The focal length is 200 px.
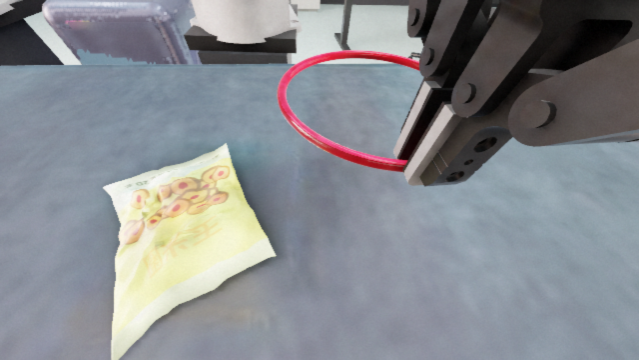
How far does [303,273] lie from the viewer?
5.14 inches

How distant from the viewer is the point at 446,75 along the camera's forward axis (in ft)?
0.222

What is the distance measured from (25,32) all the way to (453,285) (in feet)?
2.547

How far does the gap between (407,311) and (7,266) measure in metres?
0.245

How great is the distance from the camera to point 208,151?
191 millimetres

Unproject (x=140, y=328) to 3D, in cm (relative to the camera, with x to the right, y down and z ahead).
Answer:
(-9.5, 7.9, 10.8)

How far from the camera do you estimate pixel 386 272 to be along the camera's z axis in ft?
0.437

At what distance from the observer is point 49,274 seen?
0.123 metres

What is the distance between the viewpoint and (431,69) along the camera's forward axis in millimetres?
67

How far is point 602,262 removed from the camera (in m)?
0.144

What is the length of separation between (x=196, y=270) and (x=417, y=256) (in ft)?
0.471

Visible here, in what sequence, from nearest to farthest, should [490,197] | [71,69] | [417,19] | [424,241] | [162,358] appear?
[417,19] → [162,358] → [424,241] → [490,197] → [71,69]

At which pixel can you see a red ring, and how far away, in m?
(285, 106), 0.113 m

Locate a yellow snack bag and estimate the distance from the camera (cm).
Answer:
(201, 205), 13.9 cm

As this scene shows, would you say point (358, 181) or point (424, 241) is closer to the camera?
point (424, 241)

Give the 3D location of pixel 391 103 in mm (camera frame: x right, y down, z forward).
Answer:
(91, -96, 257)

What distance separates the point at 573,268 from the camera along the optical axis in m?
0.141

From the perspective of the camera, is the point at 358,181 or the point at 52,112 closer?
the point at 358,181

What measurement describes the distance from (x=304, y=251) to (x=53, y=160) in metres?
0.232
